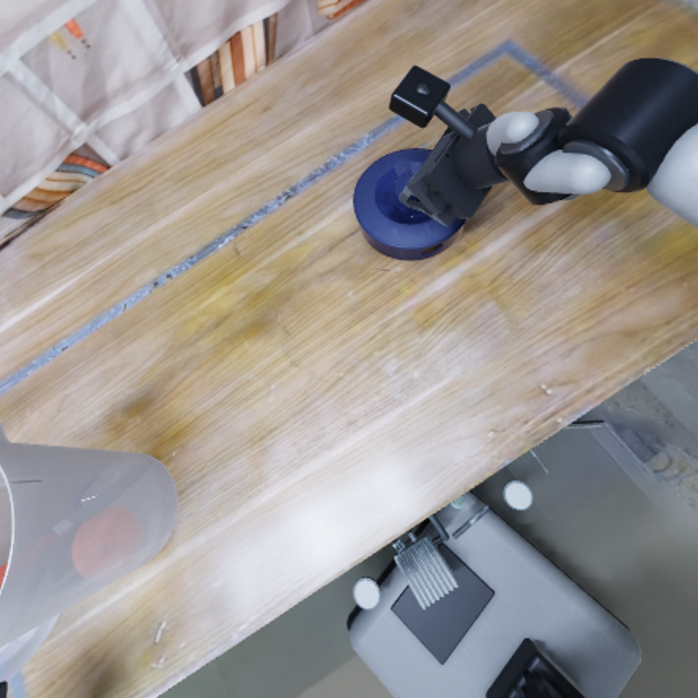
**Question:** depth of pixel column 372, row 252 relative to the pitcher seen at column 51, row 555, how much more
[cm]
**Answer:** 26.0 cm

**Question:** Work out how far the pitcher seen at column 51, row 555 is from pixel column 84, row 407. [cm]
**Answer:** 31.5 cm

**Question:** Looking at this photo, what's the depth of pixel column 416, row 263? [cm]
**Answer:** 57.2 cm

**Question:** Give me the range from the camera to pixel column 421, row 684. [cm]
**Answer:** 106.9 cm

